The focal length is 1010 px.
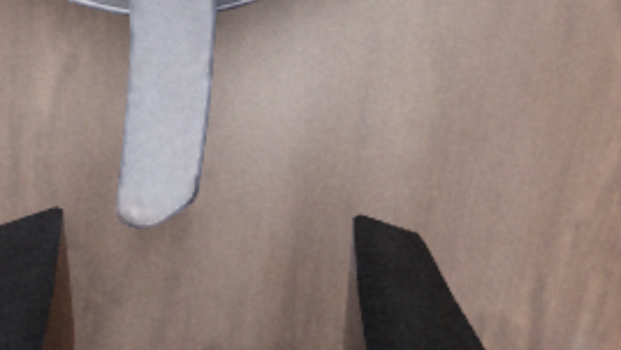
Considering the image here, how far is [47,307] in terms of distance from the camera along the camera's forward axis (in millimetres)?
116

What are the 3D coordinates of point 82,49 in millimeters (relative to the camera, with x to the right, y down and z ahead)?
(-49, -27, 217)

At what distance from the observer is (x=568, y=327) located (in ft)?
0.79

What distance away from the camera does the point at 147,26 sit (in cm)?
18.1

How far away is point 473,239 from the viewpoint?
0.769 feet

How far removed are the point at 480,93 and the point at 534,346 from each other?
0.204 ft

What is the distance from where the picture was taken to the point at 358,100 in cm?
22.4

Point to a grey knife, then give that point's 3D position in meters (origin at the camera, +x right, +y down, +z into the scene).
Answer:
(158,133), at (-0.027, -0.007, 0.179)

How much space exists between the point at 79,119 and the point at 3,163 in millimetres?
20

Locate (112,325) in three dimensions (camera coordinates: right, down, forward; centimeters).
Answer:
(-4.7, 3.5, 23.4)

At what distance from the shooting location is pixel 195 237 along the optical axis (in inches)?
9.05

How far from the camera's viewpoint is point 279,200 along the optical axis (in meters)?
0.23

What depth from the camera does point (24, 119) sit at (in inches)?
8.67
